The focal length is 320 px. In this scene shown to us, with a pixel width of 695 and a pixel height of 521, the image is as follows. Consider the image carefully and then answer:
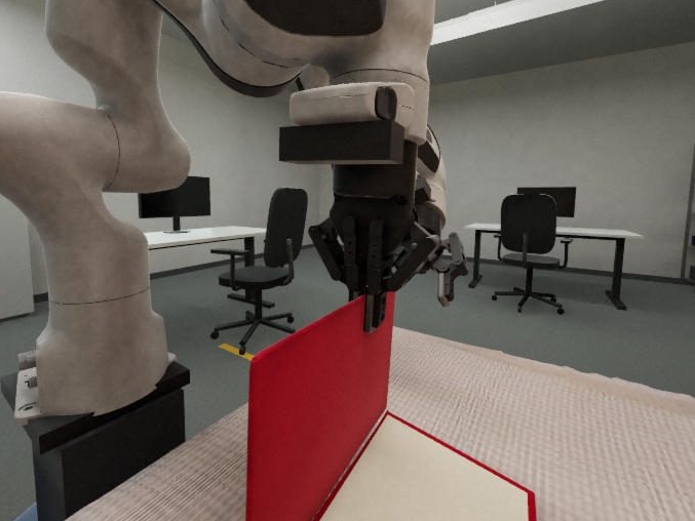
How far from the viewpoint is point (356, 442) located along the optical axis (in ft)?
1.075

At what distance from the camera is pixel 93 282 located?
15.95 inches

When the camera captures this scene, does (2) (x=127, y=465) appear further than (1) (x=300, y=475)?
Yes

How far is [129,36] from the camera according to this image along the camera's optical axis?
34.7 cm

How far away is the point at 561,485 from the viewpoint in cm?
34.7

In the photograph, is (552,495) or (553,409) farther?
(553,409)

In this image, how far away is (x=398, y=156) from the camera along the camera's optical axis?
20.6cm

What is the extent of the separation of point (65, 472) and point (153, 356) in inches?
5.54

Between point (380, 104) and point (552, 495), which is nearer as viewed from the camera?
point (380, 104)

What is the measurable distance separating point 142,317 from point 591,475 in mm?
574

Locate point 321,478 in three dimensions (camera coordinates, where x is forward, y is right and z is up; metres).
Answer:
(0.271, -0.018, -0.167)

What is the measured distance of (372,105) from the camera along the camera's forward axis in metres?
0.190

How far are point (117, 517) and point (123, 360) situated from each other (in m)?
0.182

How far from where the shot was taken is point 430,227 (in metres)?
0.456

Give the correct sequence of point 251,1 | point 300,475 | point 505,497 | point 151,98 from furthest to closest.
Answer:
point 151,98
point 505,497
point 300,475
point 251,1

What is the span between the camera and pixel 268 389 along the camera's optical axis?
19.2 centimetres

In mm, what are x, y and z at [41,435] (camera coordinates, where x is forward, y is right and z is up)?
(385, -338, -188)

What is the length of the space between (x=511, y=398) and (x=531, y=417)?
4.2cm

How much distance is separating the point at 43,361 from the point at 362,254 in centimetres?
41.5

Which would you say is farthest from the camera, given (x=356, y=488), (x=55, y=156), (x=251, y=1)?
(x=55, y=156)

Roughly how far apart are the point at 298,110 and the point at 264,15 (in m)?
0.058

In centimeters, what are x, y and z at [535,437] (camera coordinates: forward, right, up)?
(41.1, 23.3, -21.0)

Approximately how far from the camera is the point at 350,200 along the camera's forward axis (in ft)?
0.933
